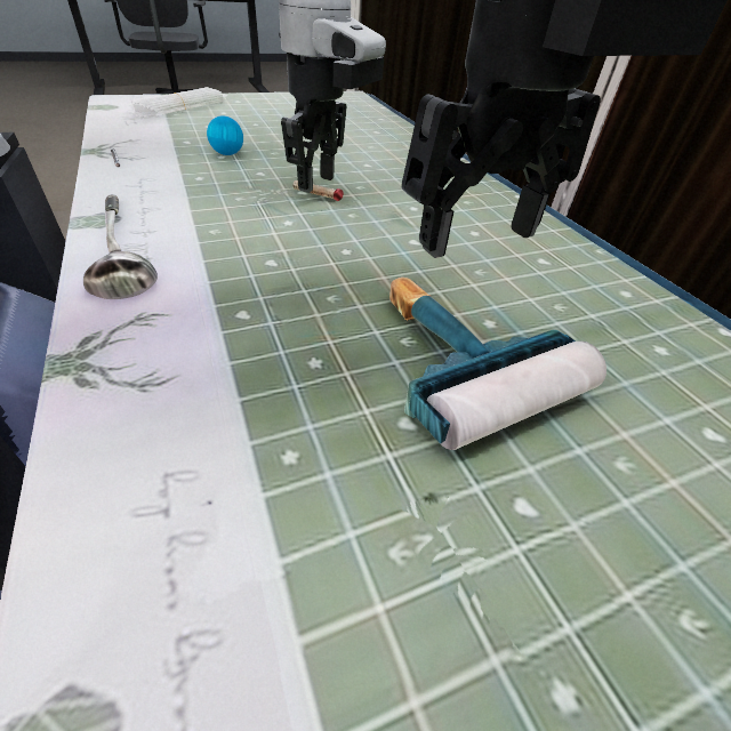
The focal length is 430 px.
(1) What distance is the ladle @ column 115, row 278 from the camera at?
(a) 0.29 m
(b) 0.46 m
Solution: b
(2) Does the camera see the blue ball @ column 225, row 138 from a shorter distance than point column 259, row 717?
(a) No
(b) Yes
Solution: a
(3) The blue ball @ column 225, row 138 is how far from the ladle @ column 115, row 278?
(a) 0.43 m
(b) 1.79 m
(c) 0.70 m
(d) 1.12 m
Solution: a
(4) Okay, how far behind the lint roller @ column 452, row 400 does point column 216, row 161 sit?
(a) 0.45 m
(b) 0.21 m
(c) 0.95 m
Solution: a
